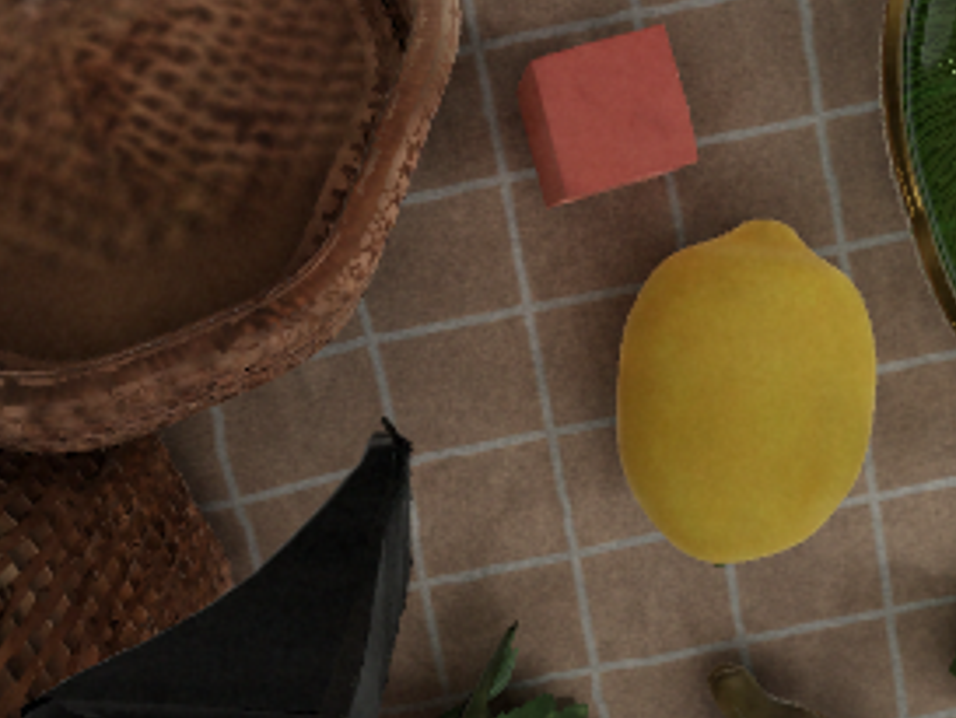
[request] Jaw opening for the red cube block located at (593, 89)? Round it.
[reply] My estimate is 4 cm.
[request] I want to know how far the yellow lemon located at (793, 383) is from the camera. Round it.
[reply] 18 cm or so.
[request] Sanity check: how long is the yellow lemon located at (793, 383) really? Round it.
[reply] It's about 8 cm long.
